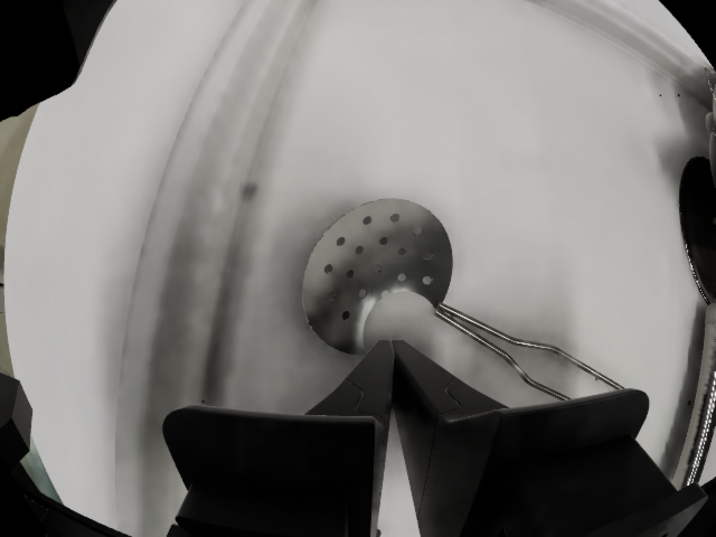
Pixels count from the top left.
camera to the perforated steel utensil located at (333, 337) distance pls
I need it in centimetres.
~10.9 cm

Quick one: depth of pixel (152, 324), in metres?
~0.092 m

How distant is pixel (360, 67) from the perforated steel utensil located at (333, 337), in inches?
~4.2 in

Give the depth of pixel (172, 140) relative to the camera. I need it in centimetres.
~13.0 cm

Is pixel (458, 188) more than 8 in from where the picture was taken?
no

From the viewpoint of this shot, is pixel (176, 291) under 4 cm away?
no

